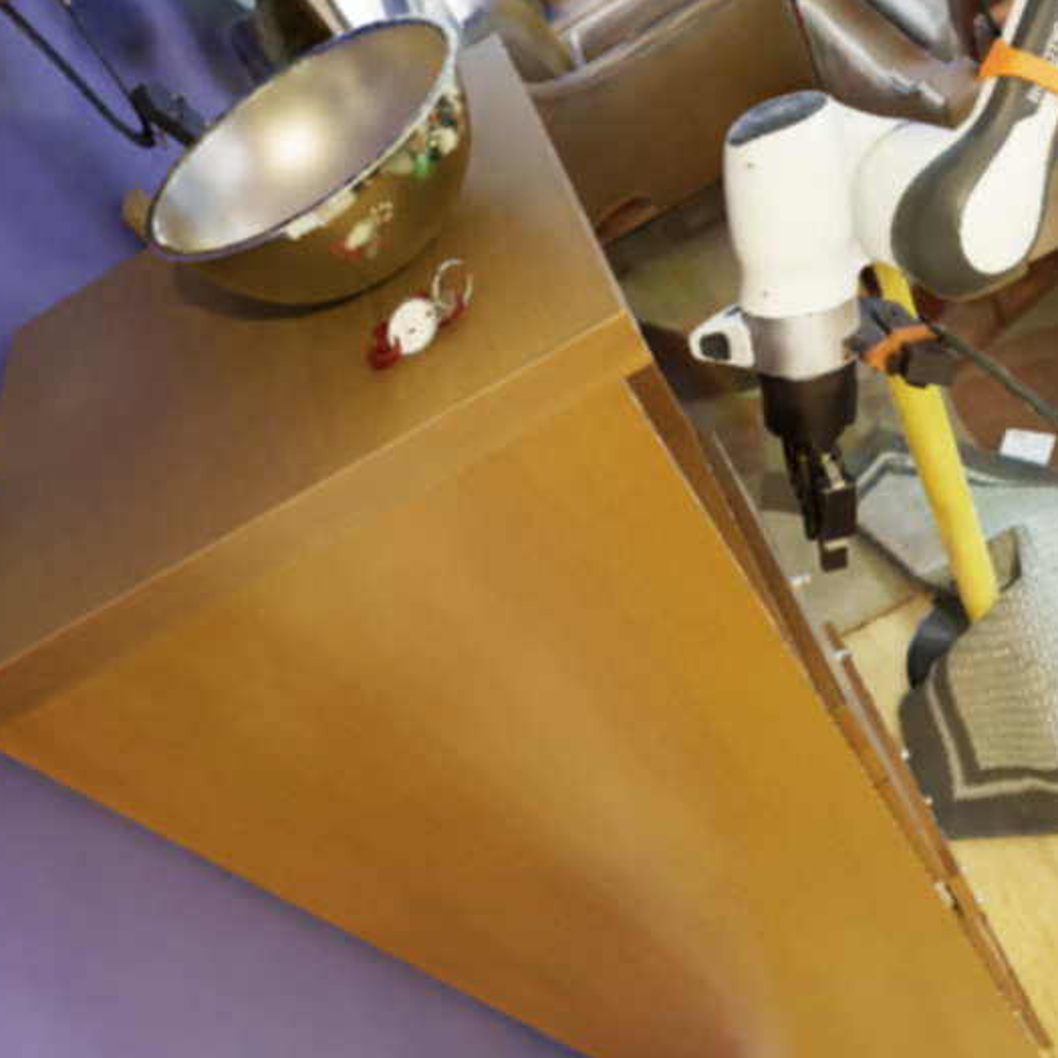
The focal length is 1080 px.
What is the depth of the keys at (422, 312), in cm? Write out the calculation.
True size ~ 7.0 cm
Opposite edges: (368, 364), (468, 270)
Size in the image = sqrt((468 - 368)**2 + (364 - 270)**2) = 137 px
Distance = focal length * true size / size in the image = 1080 * 7.0 / 137 = 55.2 cm
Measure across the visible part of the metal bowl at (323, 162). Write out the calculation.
True size ~ 16.7 cm
Opposite edges: (200, 271), (461, 76)
Size in the image = sqrt((461 - 200)**2 + (271 - 76)**2) = 326 px
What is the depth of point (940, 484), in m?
1.562
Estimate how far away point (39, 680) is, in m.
0.557
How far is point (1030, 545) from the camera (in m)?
1.764
